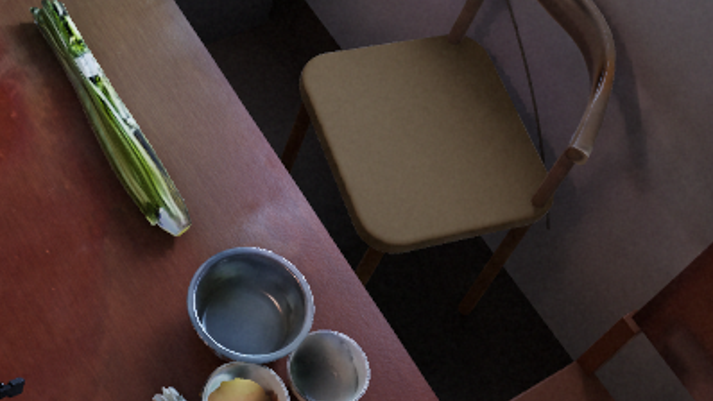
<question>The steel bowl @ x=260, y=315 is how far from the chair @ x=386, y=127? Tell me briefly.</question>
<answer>Around 2.3 feet.</answer>
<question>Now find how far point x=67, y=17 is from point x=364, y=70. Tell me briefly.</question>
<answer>2.3 feet or so.</answer>
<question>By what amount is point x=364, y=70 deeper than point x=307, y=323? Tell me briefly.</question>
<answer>2.4 feet more distance.</answer>
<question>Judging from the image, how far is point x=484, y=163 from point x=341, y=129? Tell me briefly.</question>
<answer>It comes to 0.9 feet.</answer>
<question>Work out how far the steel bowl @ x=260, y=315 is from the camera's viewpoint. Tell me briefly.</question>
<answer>The camera is 5.1 feet from the steel bowl @ x=260, y=315.</answer>
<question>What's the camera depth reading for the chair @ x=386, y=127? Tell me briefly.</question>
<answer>7.1 feet, roughly.</answer>
